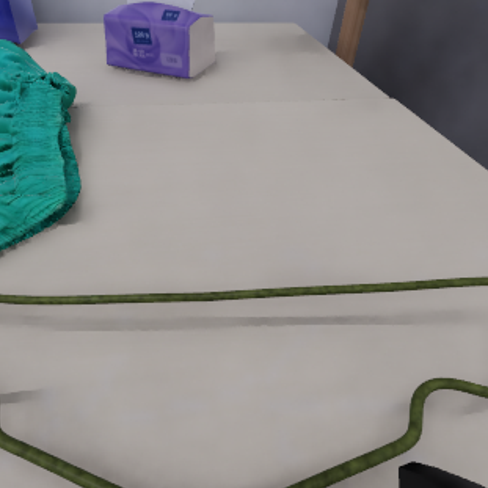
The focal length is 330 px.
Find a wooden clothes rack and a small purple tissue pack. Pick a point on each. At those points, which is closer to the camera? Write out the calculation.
Wooden clothes rack: pixel (353, 5), depth ≈ 50.4 cm
Small purple tissue pack: pixel (184, 43), depth ≈ 39.7 cm
Depths: 39.7 < 50.4
Answer: small purple tissue pack
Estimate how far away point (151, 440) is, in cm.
13.8
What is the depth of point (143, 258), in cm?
20.9
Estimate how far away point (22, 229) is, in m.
0.212
